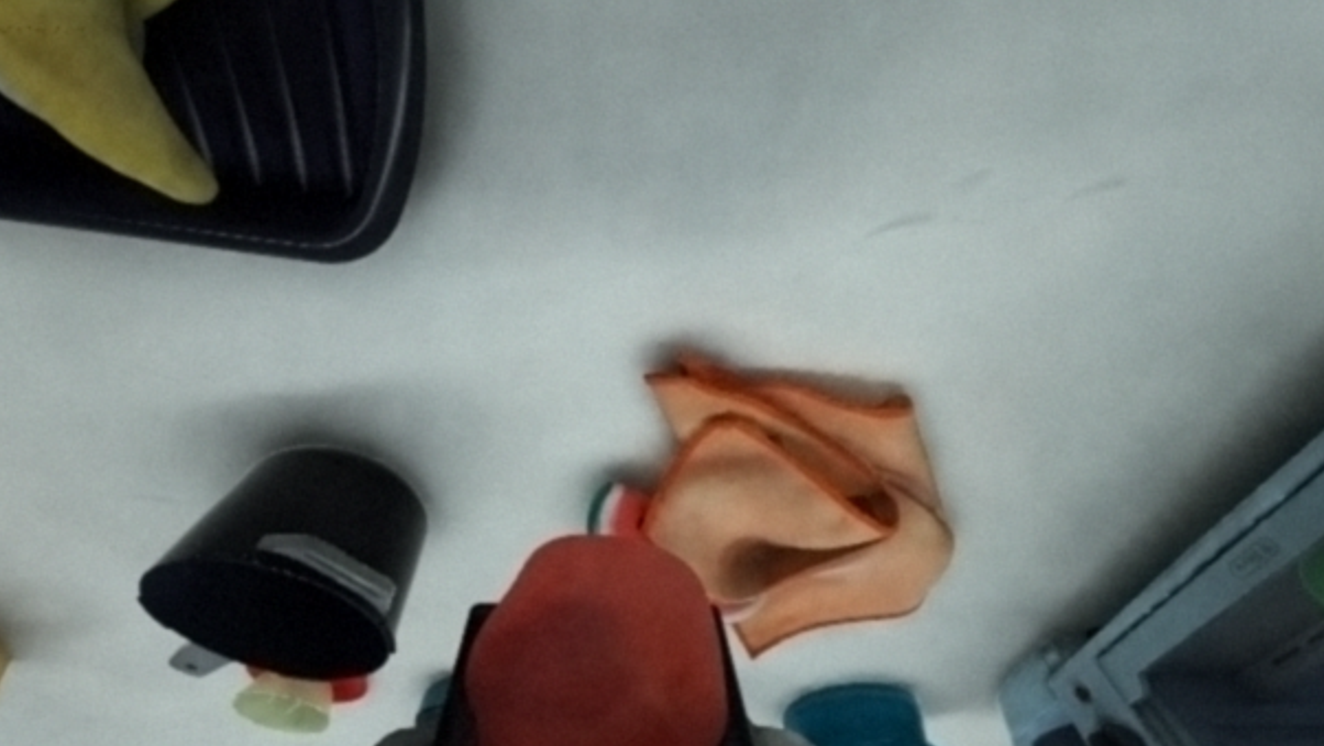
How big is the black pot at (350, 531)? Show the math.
Actual size: about 13.1 cm
Edges: (278, 675), (287, 448)
Size in the image = sqrt((287 - 278)^2 + (675 - 448)^2) = 227 px
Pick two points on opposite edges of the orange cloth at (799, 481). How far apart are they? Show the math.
Actual size: about 15.2 cm
Edges: (642, 527), (925, 446)
Size in the image = sqrt((925 - 642)^2 + (527 - 446)^2) = 294 px
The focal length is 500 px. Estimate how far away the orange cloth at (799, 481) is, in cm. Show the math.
Distance from the camera = focal length * actual size / size in the image = 500 * 15.2 / 294 = 25.9 cm
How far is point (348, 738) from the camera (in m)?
0.564
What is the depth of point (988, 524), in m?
0.312
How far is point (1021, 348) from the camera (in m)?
0.234
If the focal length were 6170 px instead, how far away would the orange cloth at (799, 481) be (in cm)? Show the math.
Distance from the camera = focal length * actual size / size in the image = 6170 * 15.2 / 294 = 319.0 cm
